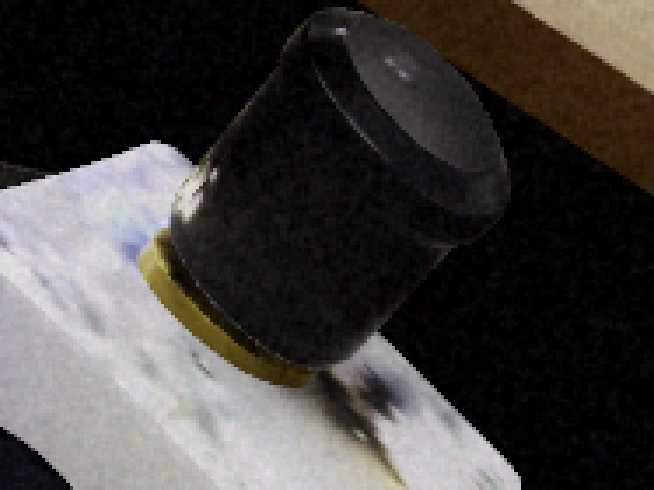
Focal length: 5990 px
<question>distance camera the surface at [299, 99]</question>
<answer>81.1 centimeters</answer>
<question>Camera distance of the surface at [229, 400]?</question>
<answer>81.7 centimeters</answer>
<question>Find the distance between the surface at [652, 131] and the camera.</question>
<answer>113.0 centimeters</answer>
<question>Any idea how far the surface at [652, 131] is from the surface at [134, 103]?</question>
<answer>107.9 centimeters</answer>
